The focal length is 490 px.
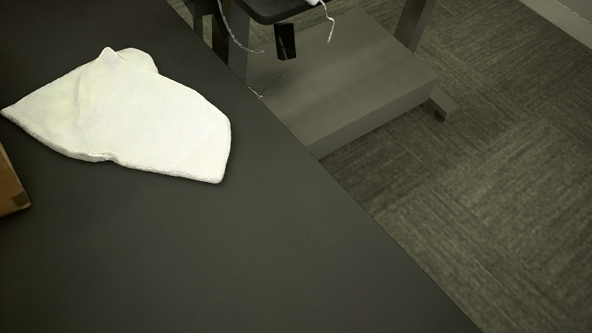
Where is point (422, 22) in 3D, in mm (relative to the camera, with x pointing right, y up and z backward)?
(449, 509, -1730)

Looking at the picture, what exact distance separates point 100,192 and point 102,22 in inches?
15.00

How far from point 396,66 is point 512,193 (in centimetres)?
61.3

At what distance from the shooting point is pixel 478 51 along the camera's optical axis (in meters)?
2.198

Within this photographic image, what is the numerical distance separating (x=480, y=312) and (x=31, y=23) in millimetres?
1361

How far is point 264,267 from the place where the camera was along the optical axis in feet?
2.205

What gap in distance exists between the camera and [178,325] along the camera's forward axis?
0.611 m

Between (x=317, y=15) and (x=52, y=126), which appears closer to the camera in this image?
(x=52, y=126)

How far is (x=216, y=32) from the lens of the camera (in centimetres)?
121.7

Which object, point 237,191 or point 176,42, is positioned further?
point 176,42

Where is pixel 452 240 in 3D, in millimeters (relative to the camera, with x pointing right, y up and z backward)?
(509, -241, -1585)

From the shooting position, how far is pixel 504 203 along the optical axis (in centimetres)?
170.4

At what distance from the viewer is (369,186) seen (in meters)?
1.671

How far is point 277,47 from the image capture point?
0.872m

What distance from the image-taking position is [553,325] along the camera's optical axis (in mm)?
1457

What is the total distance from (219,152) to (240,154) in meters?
0.036

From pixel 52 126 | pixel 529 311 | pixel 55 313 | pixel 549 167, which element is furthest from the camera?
pixel 549 167

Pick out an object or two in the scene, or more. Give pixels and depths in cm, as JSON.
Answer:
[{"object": "white cloth", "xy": [99, 126], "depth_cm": 75.6}]
